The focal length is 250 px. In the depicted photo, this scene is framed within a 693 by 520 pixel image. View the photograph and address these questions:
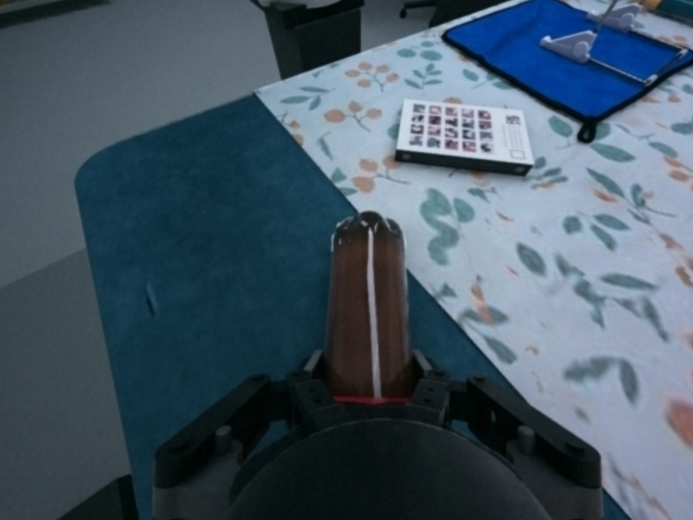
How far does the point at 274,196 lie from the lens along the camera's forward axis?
0.271 meters

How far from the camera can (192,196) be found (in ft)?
0.905

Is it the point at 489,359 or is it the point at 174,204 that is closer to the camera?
the point at 489,359

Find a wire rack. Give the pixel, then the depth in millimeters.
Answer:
(570, 44), 343 millimeters

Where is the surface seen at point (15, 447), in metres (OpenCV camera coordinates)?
(-0.969, 0.552, 0.819)

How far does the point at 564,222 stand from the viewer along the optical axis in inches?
9.23

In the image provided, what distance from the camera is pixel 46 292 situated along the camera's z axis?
1.046 metres

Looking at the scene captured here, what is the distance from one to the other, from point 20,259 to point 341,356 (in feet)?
5.412

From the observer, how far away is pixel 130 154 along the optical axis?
311 millimetres

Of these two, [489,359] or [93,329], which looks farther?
[93,329]

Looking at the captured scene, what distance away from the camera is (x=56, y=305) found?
1.020 meters

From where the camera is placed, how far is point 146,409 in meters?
0.188

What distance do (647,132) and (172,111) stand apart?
6.593ft

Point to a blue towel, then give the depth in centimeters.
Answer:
(516, 38), 38.3 centimeters

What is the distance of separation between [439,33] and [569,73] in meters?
0.215

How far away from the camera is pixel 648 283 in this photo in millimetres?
203

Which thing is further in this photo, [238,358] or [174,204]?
[174,204]

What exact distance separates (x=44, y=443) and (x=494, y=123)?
1.382 m

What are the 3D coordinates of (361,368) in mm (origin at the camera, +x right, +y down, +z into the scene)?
(9, 58, 137)
